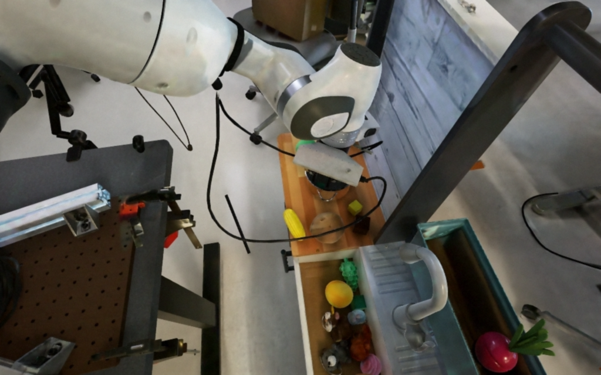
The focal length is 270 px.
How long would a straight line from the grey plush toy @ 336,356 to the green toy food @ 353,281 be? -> about 6.8 in
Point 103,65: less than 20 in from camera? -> yes
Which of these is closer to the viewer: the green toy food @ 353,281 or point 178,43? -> point 178,43
